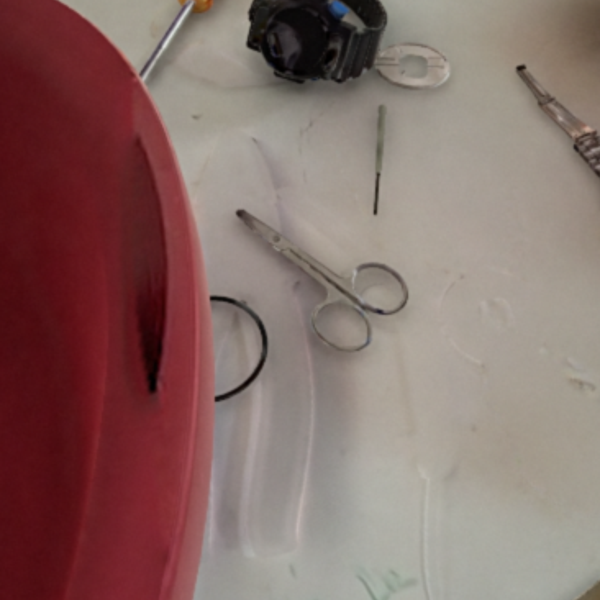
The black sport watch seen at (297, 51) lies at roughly 0.316 m from the camera.
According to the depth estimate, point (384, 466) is 0.224 m from the camera.
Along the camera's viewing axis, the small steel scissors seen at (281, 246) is 0.273 m out.
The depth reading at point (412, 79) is 0.331 m.
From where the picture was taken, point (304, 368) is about 0.246 m away.
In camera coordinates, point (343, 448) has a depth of 0.228 m.
